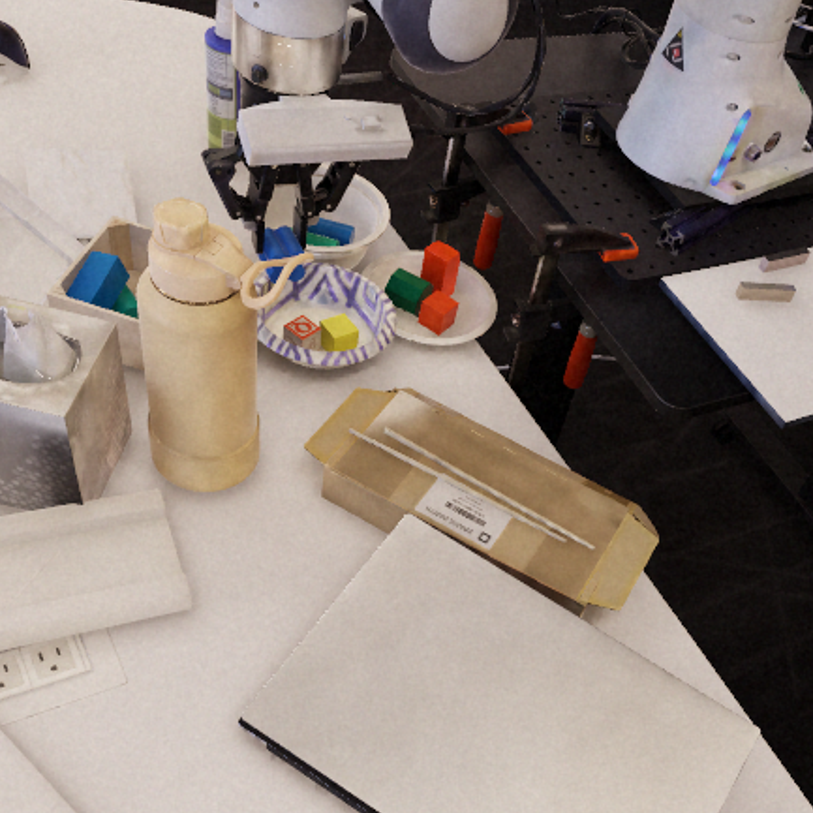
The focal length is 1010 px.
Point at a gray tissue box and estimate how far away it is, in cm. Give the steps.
Position in the image: (51, 395)
Edge pixels: (1, 505), (48, 306)
Span in the image = sqrt((48 - 1)^2 + (505 - 306)^2) = 204 px
Actual span ≈ 17.0 cm
Distance = focal length * actual span / span in the image = 1010 * 17.0 / 204 = 84.2 cm
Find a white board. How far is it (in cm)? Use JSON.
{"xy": [806, 329], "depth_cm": 96.3}
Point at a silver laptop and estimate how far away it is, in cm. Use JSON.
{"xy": [385, 705], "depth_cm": 78.0}
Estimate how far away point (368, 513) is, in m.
0.91
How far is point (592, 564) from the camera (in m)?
0.88
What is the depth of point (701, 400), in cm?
88.5
